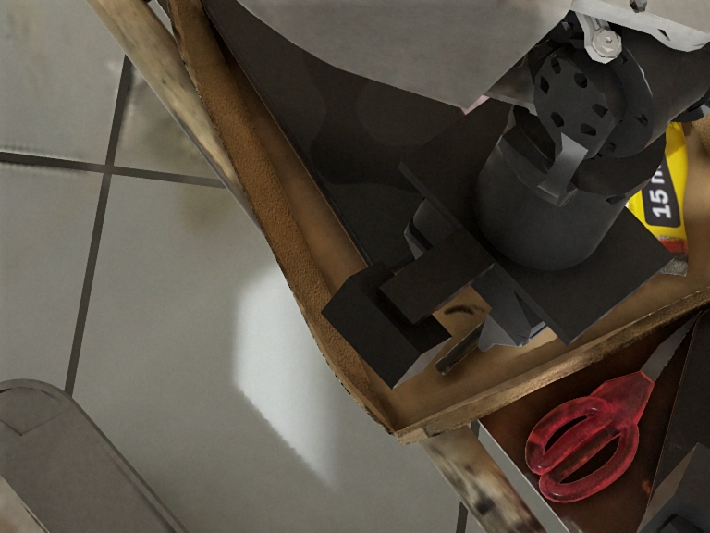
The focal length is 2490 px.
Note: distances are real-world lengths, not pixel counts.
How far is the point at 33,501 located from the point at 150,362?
11.17 inches

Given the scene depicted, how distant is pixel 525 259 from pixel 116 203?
957 millimetres

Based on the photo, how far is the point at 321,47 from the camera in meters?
0.913

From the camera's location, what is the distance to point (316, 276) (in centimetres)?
114.1

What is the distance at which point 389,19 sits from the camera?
0.884 meters

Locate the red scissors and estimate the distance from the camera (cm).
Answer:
(618, 417), 111.9 cm

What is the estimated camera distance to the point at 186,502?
1867 millimetres

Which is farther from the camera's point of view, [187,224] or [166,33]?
[187,224]

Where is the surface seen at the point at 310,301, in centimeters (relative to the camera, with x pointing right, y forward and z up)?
(-2.0, 112.4, -1.6)

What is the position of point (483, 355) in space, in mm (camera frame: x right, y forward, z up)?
(58, 1126, -40)

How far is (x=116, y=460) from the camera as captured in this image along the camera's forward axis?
1.633 m

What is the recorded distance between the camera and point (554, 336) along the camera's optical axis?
1.126 meters

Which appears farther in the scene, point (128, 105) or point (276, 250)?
point (128, 105)

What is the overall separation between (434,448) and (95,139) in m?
0.866

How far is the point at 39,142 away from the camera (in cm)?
194.2

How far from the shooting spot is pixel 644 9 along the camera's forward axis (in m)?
0.875

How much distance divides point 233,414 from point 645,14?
1.047 m
